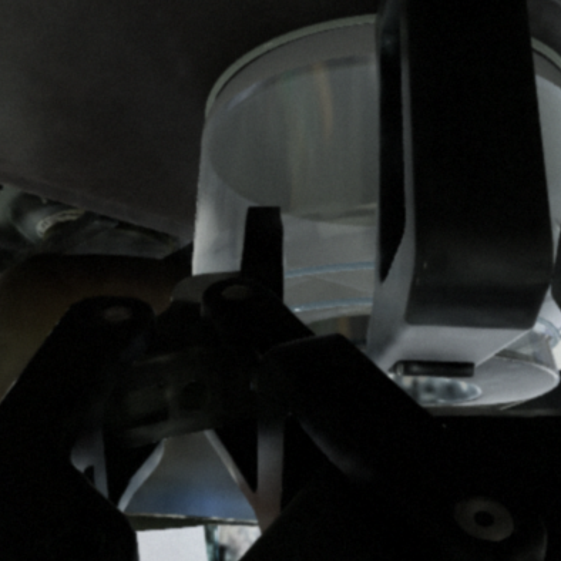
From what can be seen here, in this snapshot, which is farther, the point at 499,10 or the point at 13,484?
the point at 499,10

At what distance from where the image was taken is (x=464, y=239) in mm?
142

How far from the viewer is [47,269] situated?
402 millimetres

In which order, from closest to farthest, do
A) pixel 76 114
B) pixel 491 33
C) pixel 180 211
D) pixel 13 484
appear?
1. pixel 13 484
2. pixel 491 33
3. pixel 76 114
4. pixel 180 211

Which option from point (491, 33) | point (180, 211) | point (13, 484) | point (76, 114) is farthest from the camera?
point (180, 211)

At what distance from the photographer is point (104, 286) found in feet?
1.282

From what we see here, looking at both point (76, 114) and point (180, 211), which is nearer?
point (76, 114)

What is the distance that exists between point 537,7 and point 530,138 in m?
0.084

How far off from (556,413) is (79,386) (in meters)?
0.062

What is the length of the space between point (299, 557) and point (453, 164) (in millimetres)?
89

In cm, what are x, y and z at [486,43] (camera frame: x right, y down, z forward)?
(4.2, -4.8, 15.8)

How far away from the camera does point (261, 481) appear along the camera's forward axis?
4.46 inches

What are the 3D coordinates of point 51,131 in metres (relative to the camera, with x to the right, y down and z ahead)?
(-0.087, -0.057, 0.292)

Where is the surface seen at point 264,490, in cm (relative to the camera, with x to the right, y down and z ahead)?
(-0.2, 3.0, 11.3)

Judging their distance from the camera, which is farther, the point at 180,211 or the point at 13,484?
the point at 180,211

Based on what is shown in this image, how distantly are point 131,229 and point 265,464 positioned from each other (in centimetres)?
37.8

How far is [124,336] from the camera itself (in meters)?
0.112

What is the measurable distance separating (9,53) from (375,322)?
14.7 cm

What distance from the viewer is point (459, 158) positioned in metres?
0.148

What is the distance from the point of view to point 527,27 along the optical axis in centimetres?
16.0

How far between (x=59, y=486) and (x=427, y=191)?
0.286ft

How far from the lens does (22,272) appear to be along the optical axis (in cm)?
41.1

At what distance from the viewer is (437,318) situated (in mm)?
150
